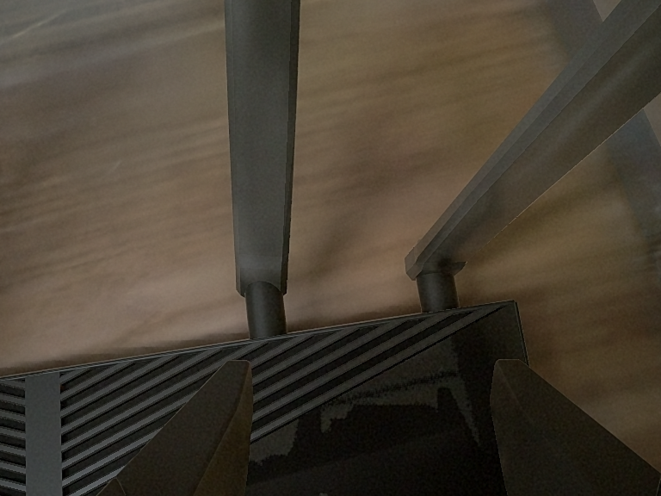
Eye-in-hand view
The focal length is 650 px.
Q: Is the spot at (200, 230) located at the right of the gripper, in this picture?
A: No
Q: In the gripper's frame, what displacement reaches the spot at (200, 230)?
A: Measured from the fingertips in the end effector's frame, the spot at (200, 230) lies 5.3 centimeters to the left, 2.4 centimeters down and 11.1 centimeters forward.
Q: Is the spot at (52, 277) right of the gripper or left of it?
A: Should be left.
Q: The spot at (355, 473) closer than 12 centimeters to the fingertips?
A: Yes
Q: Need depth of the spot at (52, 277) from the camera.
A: 22.7 centimeters from the camera.
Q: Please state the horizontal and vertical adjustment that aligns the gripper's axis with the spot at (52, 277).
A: It's 10.4 centimeters to the left and 3.9 centimeters down in the gripper's frame.
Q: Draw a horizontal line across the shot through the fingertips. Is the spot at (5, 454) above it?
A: No.
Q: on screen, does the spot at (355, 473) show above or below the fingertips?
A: The spot at (355, 473) appears below the fingertips in the image.
